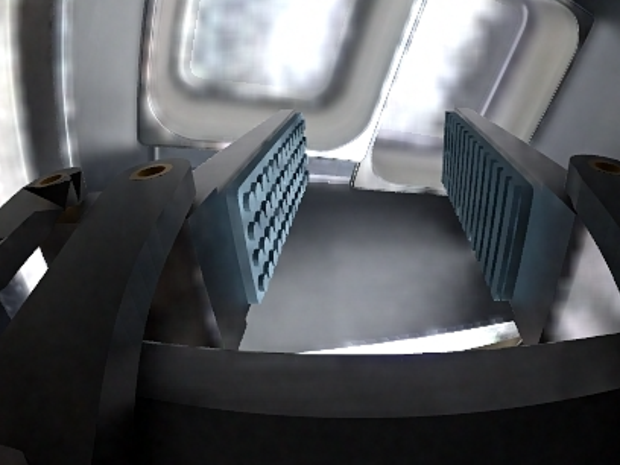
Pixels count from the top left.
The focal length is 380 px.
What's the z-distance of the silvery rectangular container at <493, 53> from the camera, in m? 0.465
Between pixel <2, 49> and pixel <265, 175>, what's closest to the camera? pixel <265, 175>
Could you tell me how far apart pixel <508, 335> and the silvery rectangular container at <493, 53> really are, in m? 0.404
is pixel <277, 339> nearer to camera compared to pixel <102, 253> no
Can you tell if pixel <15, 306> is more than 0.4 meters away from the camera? no
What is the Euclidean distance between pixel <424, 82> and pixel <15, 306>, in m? 0.522
